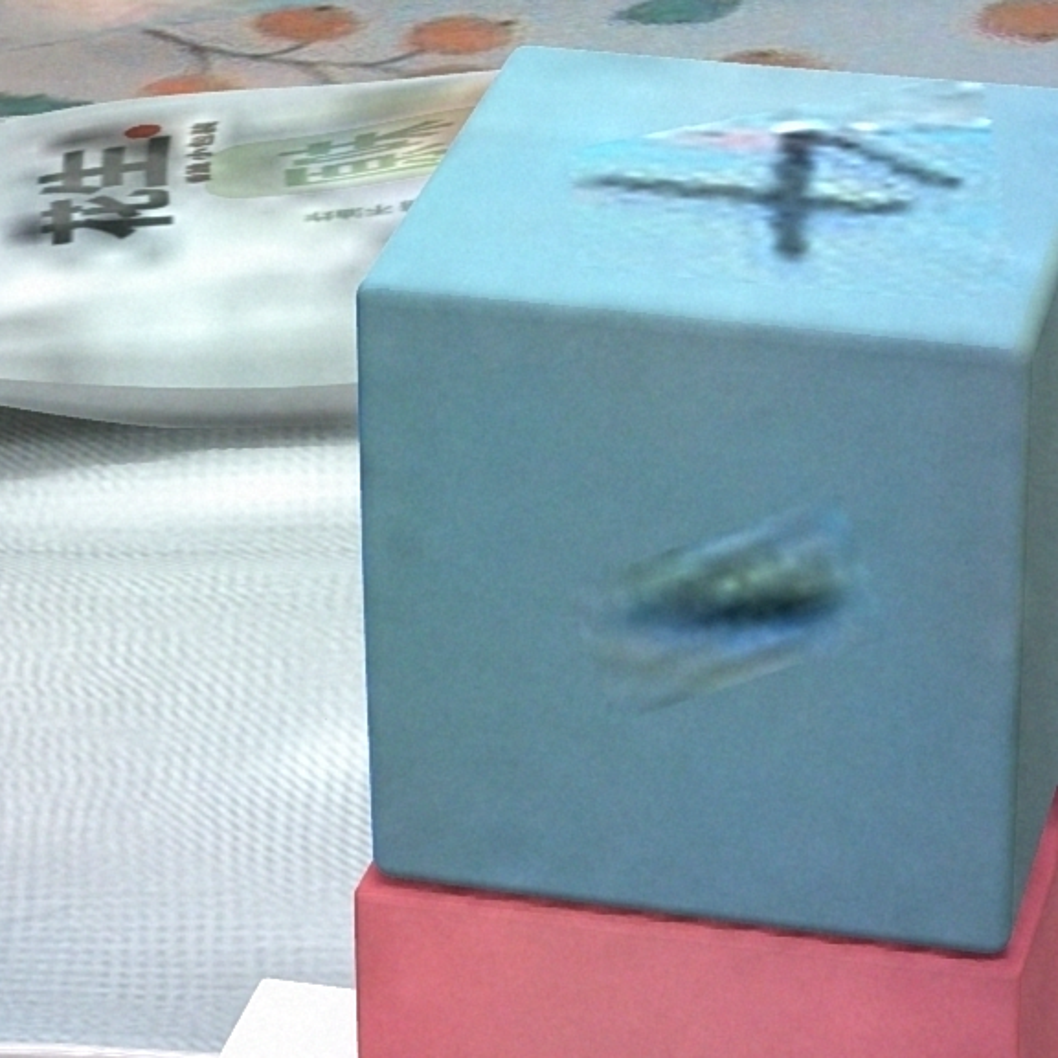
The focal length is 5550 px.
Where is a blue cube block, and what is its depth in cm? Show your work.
Location: (801, 629)
Endpoints: (707, 61), (707, 917)
Size in the image = 917 - 61 = 856 px
True size ≈ 9.5 cm
Distance = focal length · true size / size in the image = 5550 · 9.5 / 856 = 61.6 cm
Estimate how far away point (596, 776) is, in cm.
57.6
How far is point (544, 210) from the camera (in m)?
0.574
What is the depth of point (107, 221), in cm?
94.2
